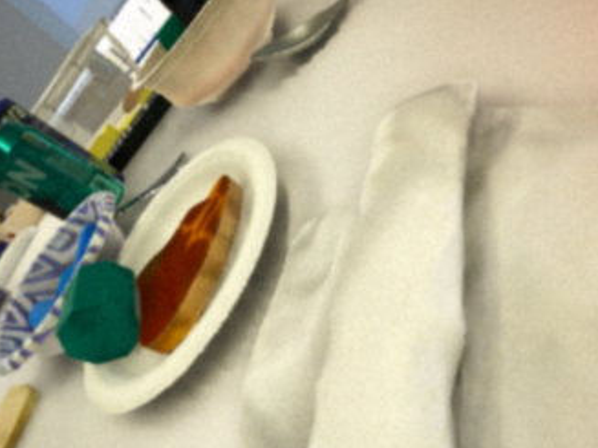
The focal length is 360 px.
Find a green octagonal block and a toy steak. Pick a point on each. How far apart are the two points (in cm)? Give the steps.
Green octagonal block: at (94, 302), depth: about 16.9 cm
Toy steak: at (189, 266), depth: about 16.7 cm
Difference across the image: about 4.8 cm
Depth difference = 16.9 - 16.7 = 0.2 cm
Straight-line distance = sqrt(difference across the image^2 + depth difference^2) = sqrt(4.8^2 + 0.2^2) = 4.8 cm
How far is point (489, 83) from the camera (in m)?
0.12
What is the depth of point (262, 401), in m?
0.10
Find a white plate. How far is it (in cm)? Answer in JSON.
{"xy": [156, 224], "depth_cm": 24.3}
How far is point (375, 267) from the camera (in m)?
0.08
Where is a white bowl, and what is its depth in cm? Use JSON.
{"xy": [203, 53], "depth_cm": 25.5}
